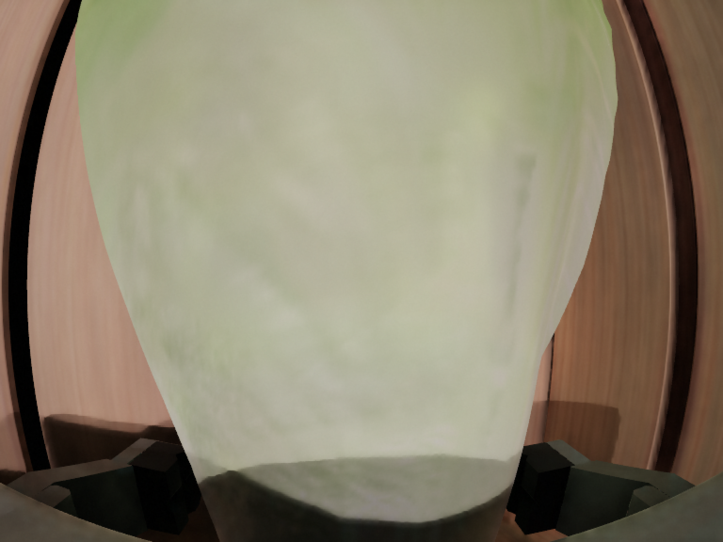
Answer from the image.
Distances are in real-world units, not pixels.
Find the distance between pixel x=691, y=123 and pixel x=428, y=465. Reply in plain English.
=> 13.8 cm
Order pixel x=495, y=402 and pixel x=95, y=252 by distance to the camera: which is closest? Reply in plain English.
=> Pixel x=495, y=402.
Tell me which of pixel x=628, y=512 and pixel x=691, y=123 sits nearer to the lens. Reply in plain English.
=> Pixel x=628, y=512, I think.
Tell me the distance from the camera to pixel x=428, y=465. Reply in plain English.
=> About 4.4 cm.
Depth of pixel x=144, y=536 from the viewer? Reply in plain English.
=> 8.9 cm, roughly.
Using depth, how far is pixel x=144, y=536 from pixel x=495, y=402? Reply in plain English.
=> roughly 12.6 cm
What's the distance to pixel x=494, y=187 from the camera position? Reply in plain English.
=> 4.1 cm or so.
